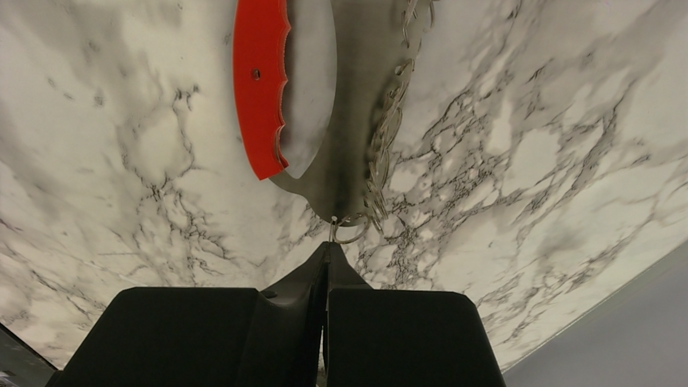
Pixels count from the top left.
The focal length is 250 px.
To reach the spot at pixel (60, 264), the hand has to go left.
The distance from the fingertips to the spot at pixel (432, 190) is 10.1 cm.
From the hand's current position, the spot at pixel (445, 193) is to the right.
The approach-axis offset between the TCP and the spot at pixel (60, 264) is 2.0 cm.
